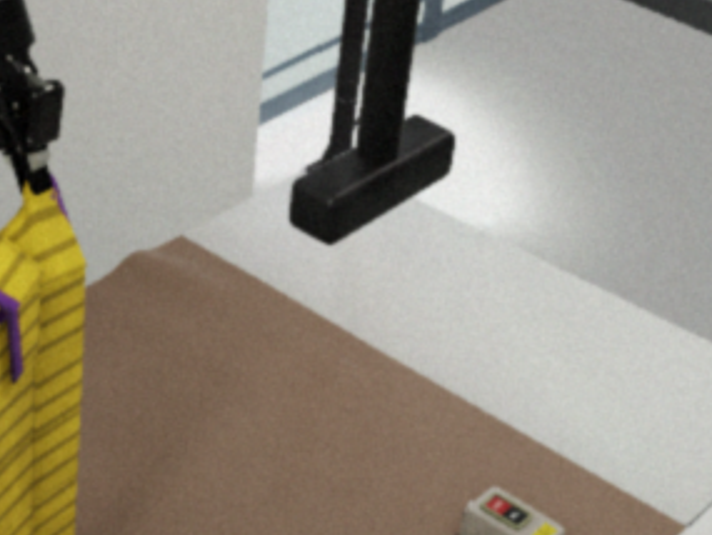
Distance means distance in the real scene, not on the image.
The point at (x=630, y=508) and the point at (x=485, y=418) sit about 0.21 m from each other.
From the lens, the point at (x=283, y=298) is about 2.33 m away.
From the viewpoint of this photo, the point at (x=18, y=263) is 1.53 m away.
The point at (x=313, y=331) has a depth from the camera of 2.28 m.
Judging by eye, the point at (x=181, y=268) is 2.34 m from the camera.
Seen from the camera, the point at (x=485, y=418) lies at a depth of 2.17 m.
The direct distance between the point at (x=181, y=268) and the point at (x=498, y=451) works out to 0.51 m.
